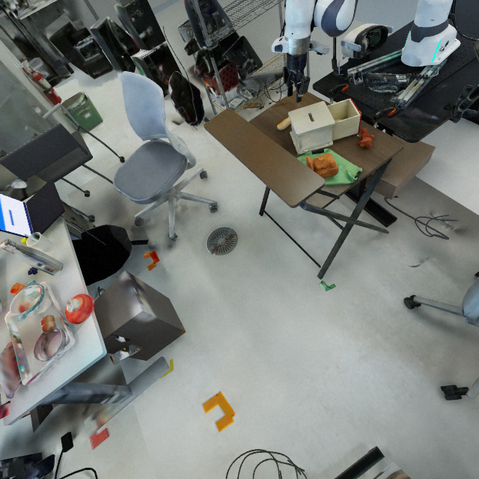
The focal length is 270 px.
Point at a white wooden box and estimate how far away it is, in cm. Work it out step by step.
Location: (338, 124)
Endpoints: (290, 134), (361, 113)
Size in the image = sqrt((361 - 290)^2 + (134 - 113)^2) = 74 px
True size: about 29.3 cm
Distance = focal length * true size / size in the image = 270 * 29.3 / 74 = 106.9 cm
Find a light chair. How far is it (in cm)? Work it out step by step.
Location: (143, 168)
Endpoints: (114, 174), (181, 138)
Size in the image = sqrt((181 - 114)^2 + (174 - 138)^2) = 76 px
True size: about 51.7 cm
Distance = focal length * true size / size in the image = 270 * 51.7 / 76 = 183.7 cm
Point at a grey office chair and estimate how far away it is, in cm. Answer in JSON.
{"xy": [413, 301], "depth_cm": 135.6}
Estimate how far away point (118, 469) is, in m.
1.357
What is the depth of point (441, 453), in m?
1.114
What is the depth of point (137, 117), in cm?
171.9
